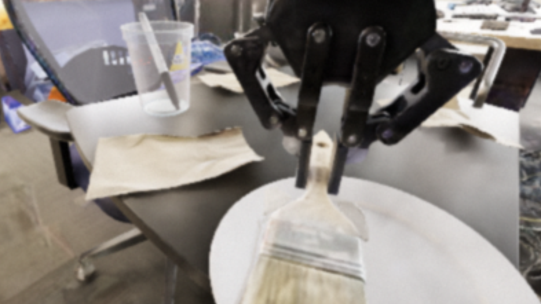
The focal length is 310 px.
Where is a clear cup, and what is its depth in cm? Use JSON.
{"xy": [168, 76], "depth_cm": 39.8}
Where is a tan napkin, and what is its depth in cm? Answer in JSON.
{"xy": [147, 158], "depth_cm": 32.5}
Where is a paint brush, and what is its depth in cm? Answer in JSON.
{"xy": [291, 288], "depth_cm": 13.5}
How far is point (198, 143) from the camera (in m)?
0.35
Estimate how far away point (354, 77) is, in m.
0.17
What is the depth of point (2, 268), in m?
1.07
